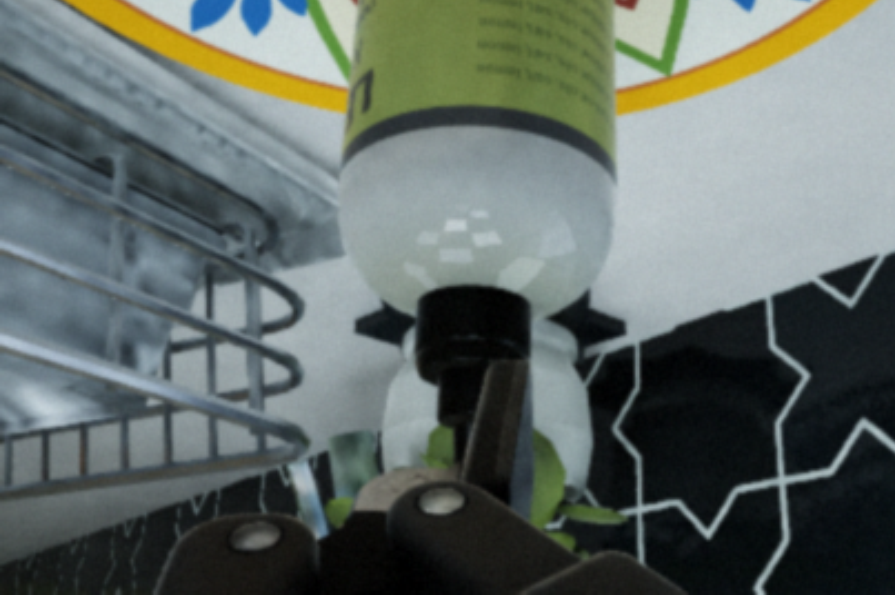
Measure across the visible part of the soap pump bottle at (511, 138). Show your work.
Real span ≈ 6.4 cm
Edges: (344, 138), (617, 138)
Span in the image = 617 - 344 = 273 px
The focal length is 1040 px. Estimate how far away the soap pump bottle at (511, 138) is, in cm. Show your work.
Depth = focal length * real span / span in the image = 1040 * 6.4 / 273 = 24.4 cm
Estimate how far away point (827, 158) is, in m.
0.445
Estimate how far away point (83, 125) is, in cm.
41.3
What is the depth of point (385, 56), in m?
0.242
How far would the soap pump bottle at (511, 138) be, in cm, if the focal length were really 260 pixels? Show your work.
Depth = focal length * real span / span in the image = 260 * 6.4 / 273 = 6.1 cm
